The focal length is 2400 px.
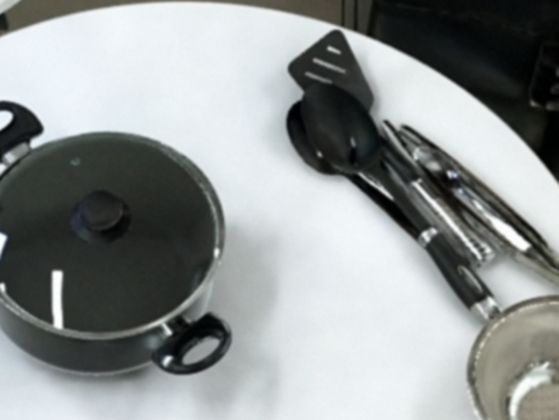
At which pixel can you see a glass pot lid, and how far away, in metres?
[60,266], 2.386 metres

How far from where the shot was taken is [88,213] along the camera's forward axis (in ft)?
7.820

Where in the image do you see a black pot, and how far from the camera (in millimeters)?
(65,355), 2411 millimeters

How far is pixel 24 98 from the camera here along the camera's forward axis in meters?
2.651

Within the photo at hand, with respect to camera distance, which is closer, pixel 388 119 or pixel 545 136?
pixel 388 119

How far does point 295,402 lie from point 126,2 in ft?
4.278

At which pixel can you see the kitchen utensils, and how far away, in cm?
(430, 196), 258.2 cm

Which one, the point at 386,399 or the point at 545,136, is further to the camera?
the point at 545,136

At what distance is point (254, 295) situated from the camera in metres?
2.530

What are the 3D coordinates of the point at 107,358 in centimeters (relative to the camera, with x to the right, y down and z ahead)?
(-17.4, 14.9, 241.2)

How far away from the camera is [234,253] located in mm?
2557

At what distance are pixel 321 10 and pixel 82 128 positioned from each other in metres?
1.072

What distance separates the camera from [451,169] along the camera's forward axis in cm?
261.3

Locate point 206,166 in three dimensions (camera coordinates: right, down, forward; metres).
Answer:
(-0.080, -0.047, 2.614)

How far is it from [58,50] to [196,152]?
0.206 meters

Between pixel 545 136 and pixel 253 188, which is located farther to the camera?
pixel 545 136

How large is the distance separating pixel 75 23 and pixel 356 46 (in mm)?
318

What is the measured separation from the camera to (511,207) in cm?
258.3

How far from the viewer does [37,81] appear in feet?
8.740

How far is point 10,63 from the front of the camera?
2676mm
